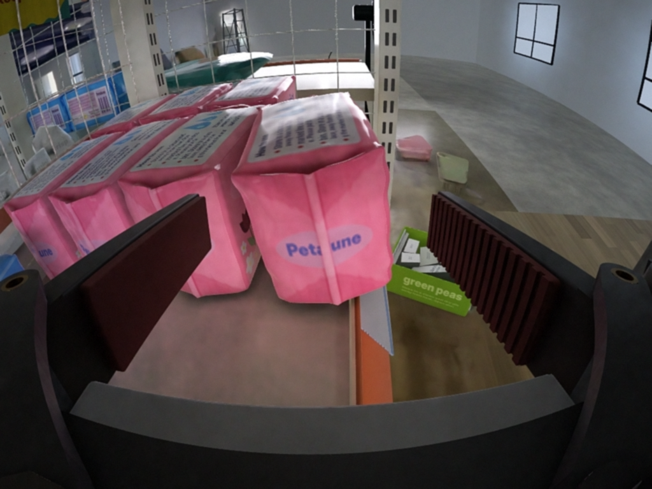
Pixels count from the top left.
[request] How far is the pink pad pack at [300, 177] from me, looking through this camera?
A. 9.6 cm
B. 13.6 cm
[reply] B
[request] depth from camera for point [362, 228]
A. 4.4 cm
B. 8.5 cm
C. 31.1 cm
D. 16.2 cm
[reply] D
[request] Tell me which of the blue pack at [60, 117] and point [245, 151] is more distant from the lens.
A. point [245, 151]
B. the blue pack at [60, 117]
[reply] B
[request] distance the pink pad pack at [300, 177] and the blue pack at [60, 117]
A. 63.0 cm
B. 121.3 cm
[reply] A
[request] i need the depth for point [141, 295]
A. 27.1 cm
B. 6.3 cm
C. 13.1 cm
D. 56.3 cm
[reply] B
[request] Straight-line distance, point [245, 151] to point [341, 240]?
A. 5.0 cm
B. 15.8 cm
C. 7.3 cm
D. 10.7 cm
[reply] C
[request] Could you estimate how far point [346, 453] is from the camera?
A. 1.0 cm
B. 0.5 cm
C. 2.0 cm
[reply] C
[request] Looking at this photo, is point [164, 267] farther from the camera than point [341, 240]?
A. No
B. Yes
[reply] A
